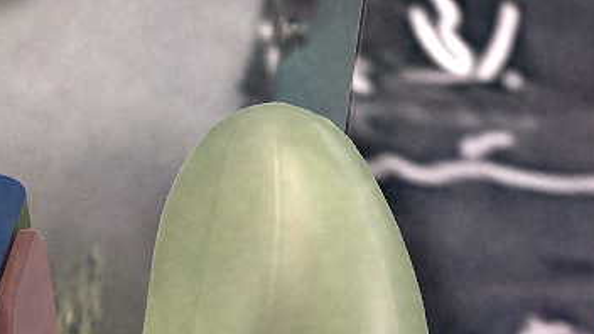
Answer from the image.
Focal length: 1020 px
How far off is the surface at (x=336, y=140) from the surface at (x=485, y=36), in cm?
That's roughly 6.7 cm.
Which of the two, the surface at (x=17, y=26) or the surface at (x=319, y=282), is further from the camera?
It would be the surface at (x=17, y=26).
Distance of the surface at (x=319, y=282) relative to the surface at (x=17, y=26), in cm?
My estimate is 16.9 cm.
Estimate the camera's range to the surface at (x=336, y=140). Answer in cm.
The surface at (x=336, y=140) sits about 27.9 cm away.
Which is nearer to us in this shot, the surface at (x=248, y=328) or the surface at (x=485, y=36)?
The surface at (x=248, y=328) is the nearer one.
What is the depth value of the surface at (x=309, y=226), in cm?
27.1 cm.
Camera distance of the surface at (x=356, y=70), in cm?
About 31.3 cm.
